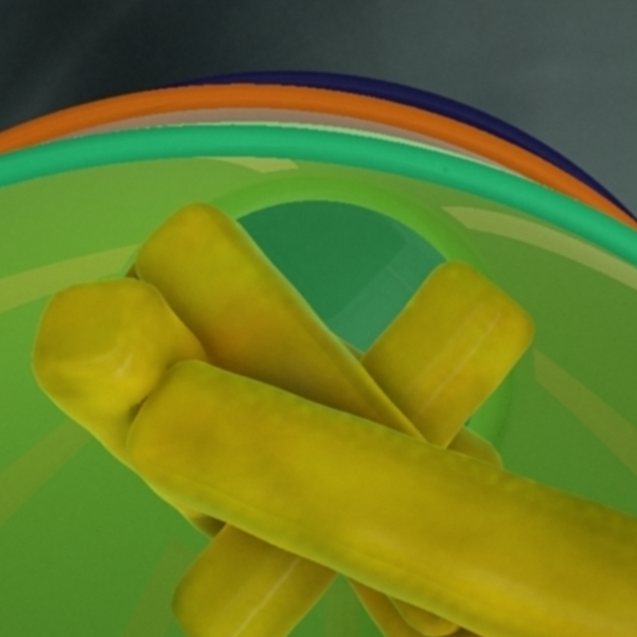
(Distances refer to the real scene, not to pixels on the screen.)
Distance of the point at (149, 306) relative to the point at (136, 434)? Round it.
1 centimetre or so.
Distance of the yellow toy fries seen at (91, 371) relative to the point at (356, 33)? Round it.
8 centimetres or so.
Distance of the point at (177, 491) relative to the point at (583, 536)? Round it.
4 centimetres or so.
